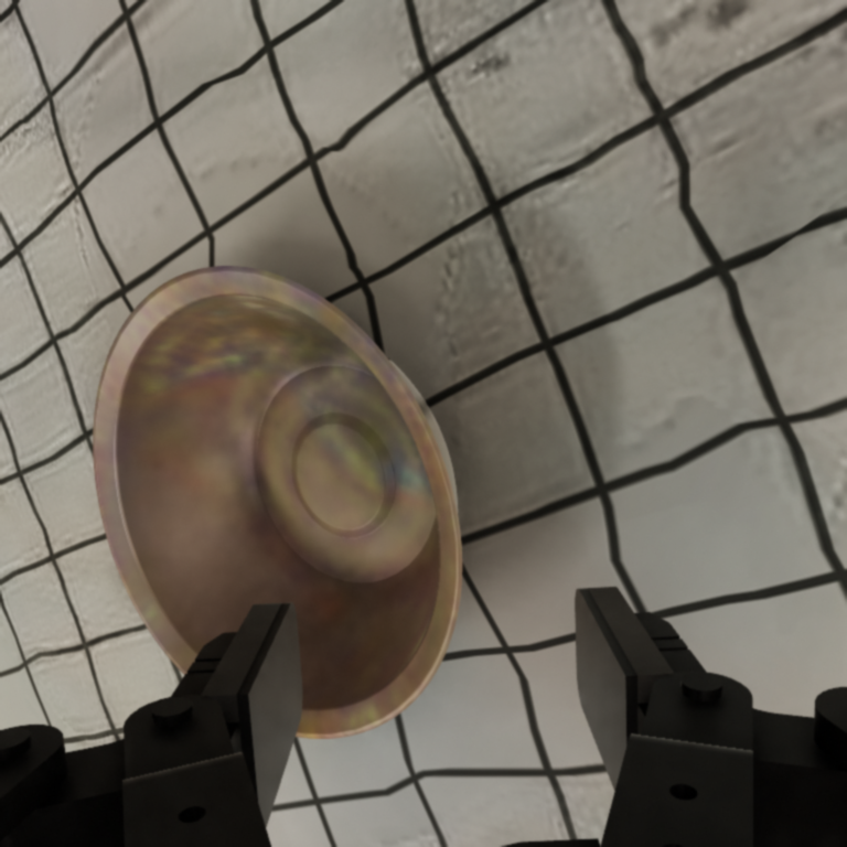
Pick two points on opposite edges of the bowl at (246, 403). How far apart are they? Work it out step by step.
True size ≈ 13.0 cm
Opposite edges: (239, 265), (317, 738)
Size in pixels = sqrt((317 - 239)^2 + (738 - 265)^2) = 479 px
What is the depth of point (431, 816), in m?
0.274
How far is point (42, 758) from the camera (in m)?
0.100
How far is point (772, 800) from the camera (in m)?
0.100
